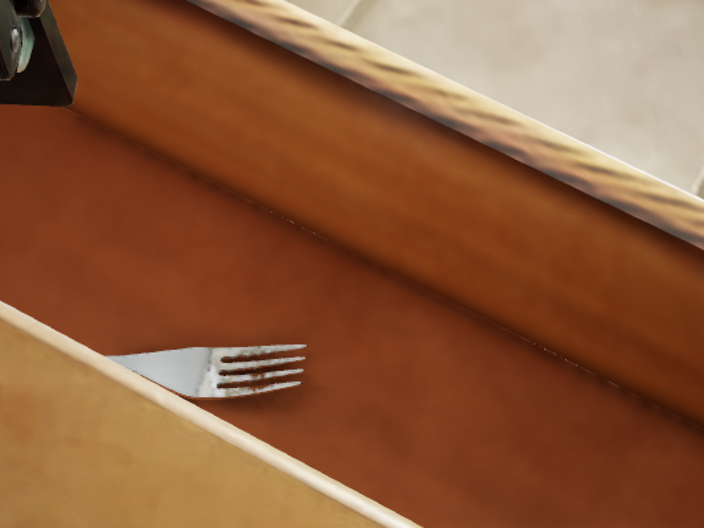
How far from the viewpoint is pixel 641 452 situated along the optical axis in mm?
802

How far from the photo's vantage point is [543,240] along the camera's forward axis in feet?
2.467

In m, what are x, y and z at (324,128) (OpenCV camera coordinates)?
(-0.010, -0.050, 0.773)

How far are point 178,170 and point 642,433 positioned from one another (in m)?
0.220

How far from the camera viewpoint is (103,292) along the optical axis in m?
0.845

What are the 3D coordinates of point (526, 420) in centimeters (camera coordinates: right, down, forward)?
(6.7, 6.0, 81.1)

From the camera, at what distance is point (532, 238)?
0.755 meters

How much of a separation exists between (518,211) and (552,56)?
927mm

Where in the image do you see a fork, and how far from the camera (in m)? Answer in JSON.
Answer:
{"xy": [186, 379], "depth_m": 0.822}

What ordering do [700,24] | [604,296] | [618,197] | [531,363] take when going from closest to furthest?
[618,197] < [604,296] < [531,363] < [700,24]

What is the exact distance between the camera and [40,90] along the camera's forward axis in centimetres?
46.0

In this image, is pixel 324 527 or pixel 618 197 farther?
pixel 618 197

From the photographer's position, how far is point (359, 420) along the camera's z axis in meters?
0.814

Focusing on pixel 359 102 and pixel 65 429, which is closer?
pixel 65 429

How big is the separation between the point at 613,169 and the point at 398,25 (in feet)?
3.210

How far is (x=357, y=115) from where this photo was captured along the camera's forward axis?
0.750 metres

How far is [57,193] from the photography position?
868mm

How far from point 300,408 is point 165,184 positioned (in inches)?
4.62
